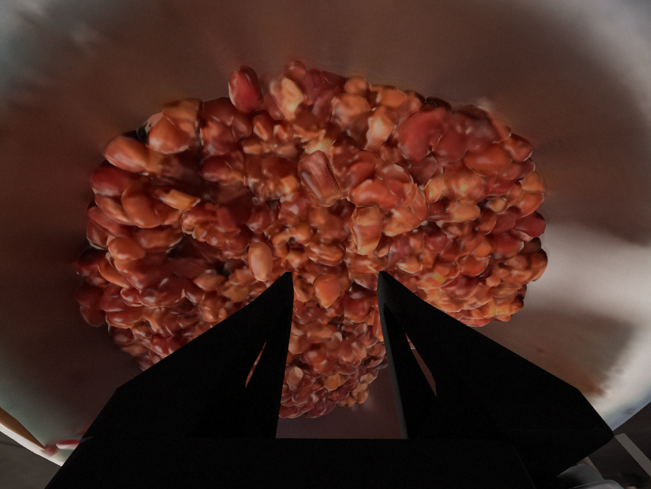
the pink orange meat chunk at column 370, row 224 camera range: 16.7 centimeters
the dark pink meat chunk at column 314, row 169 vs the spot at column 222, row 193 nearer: the dark pink meat chunk at column 314, row 169
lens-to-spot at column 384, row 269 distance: 20.3 centimeters
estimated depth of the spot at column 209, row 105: 15.3 centimeters
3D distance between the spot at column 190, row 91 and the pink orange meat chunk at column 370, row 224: 14.3 centimeters
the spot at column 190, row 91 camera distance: 15.1 centimeters
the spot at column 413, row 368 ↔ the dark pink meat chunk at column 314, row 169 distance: 11.8 centimeters
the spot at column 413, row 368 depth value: 9.1 centimeters
